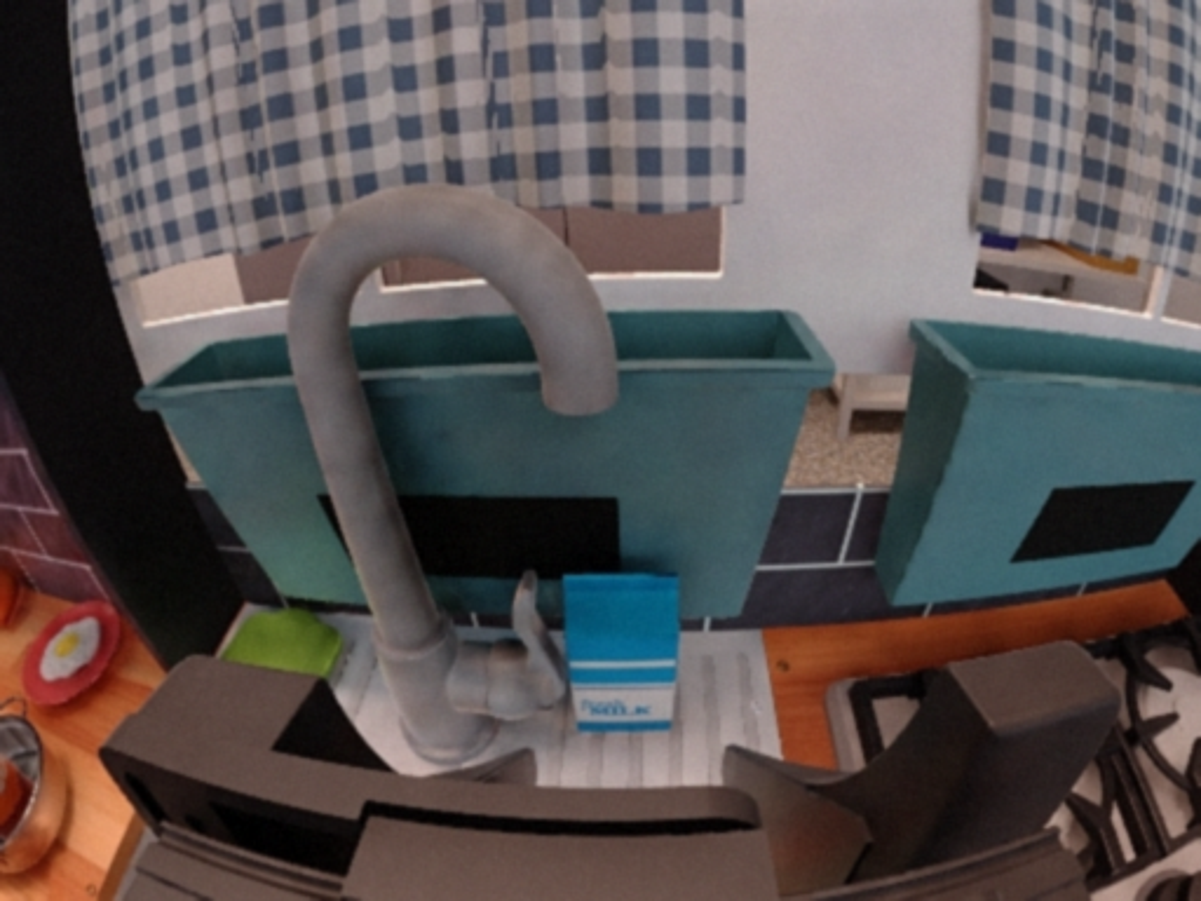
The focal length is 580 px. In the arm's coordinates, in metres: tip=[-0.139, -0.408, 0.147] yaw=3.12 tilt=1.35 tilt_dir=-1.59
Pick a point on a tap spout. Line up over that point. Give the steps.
Tap spout: at (327, 296)
Going straight down, the gripper lands at: (630, 886)
Gap right in the picture: about -0.074 m
Gap up in the picture: about 0.057 m
Picture right, in the arm's axes = (cos(yaw), sin(yaw)) = (cos(3.12), sin(3.12)) = (-1.000, 0.022)
Picture up, in the arm's axes = (-sin(yaw), cos(yaw)) = (-0.022, -1.000)
Move = gap right * picture right + gap up * picture up = -0.074 * (-1.000, 0.022) + 0.057 * (-0.022, -1.000) = (0.073, -0.059) m
New position = tip + move = (-0.139, -0.408) + (0.073, -0.059) = (-0.066, -0.467) m
Distance to move = sqrt(0.073^2 + (-0.059)^2) = 0.094 m
Lined up to begin with (within 0.02 m)? 0.094 >= 0.02, so no
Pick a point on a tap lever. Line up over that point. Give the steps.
Tap lever: at (538, 669)
Going straight down, the gripper lands at: (630, 886)
Gap right in the picture: about -0.035 m
Gap up in the picture: about 0.059 m
Picture right, in the arm's axes = (cos(yaw), sin(yaw)) = (cos(3.12), sin(3.12)) = (-1.000, 0.022)
Picture up, in the arm's axes = (-sin(yaw), cos(yaw)) = (-0.022, -1.000)
Move = gap right * picture right + gap up * picture up = -0.035 * (-1.000, 0.022) + 0.059 * (-0.022, -1.000) = (0.034, -0.060) m
New position = tip + move = (-0.139, -0.408) + (0.034, -0.060) = (-0.105, -0.468) m
Distance to move = sqrt(0.034^2 + (-0.060)^2) = 0.069 m
Lined up to begin with (within 0.02 m)? 0.069 >= 0.02, so no
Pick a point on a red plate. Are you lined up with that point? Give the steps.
Red plate: at (109, 615)
Going straight down, the gripper lands at: (630, 886)
Gap right in the picture: about -0.353 m
Gap up in the picture: about 0.097 m
Picture right, in the arm's axes = (cos(yaw), sin(yaw)) = (cos(3.12), sin(3.12)) = (-1.000, 0.022)
Picture up, in the arm's axes = (-sin(yaw), cos(yaw)) = (-0.022, -1.000)
Move = gap right * picture right + gap up * picture up = -0.353 * (-1.000, 0.022) + 0.097 * (-0.022, -1.000) = (0.351, -0.105) m
New position = tip + move = (-0.139, -0.408) + (0.351, -0.105) = (0.212, -0.513) m
Distance to move = sqrt(0.351^2 + (-0.105)^2) = 0.366 m
Lined up (within 0.02 m)? 0.366 >= 0.02, so no
